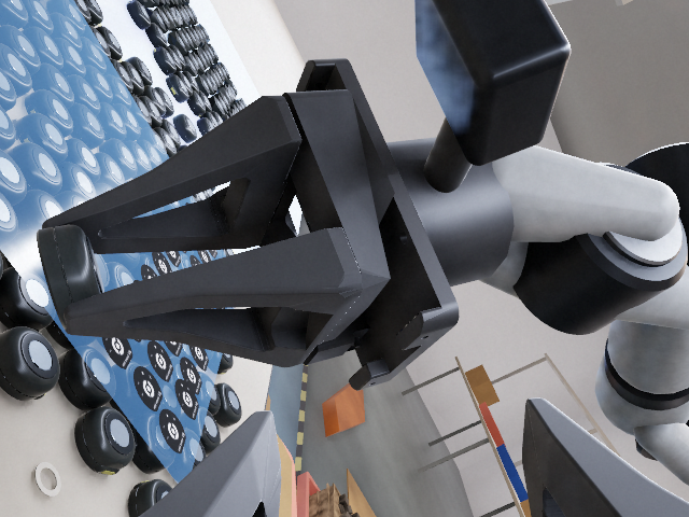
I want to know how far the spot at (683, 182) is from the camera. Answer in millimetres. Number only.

276

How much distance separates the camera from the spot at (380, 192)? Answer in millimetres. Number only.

208

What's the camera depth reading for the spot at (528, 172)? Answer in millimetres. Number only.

234

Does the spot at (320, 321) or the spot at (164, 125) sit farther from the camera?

spot at (164, 125)

